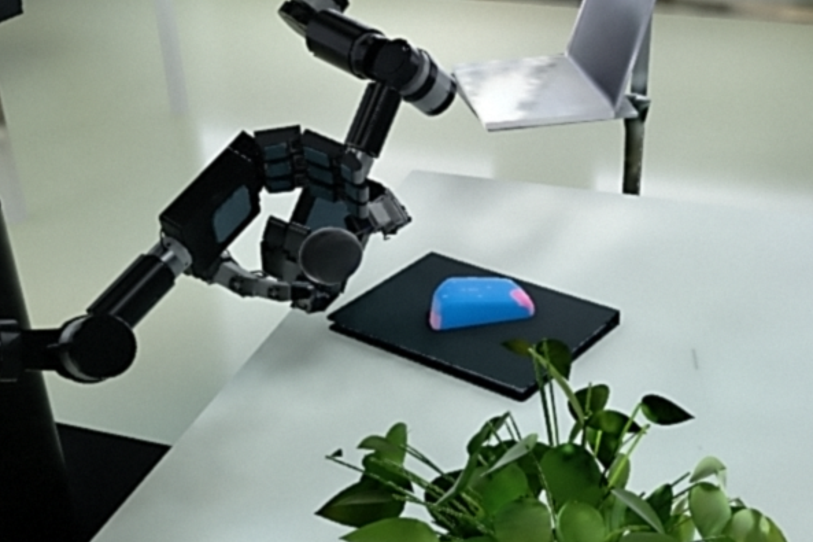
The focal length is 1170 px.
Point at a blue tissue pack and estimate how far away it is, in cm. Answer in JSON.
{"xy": [496, 292], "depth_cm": 157.9}
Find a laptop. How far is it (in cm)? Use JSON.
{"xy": [525, 92], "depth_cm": 208.1}
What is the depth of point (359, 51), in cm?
162.2
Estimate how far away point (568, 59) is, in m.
2.233
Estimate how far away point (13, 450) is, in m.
1.597
